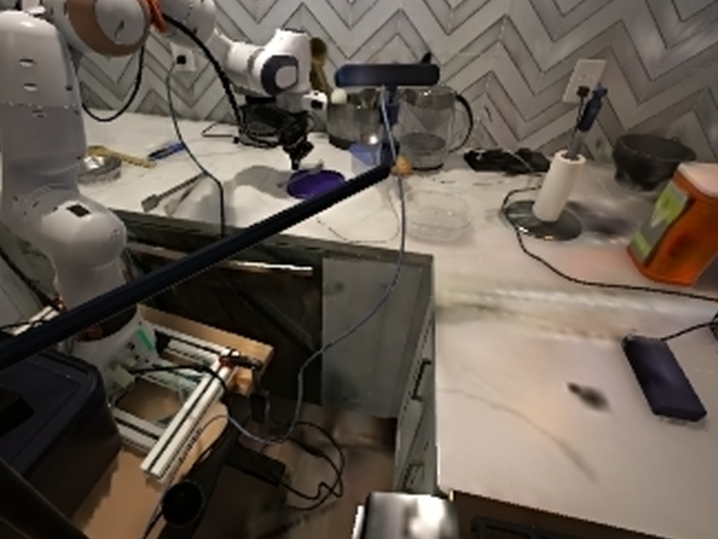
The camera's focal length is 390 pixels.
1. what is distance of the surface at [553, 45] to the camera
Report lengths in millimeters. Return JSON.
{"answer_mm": 1158}
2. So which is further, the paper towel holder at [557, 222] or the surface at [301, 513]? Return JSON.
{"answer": "surface at [301, 513]"}
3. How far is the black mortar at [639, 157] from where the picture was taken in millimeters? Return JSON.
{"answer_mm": 1130}
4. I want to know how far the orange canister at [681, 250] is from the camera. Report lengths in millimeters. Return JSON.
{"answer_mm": 842}
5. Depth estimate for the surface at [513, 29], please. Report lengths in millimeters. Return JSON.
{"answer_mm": 1144}
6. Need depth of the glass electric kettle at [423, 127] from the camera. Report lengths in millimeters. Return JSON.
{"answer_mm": 1115}
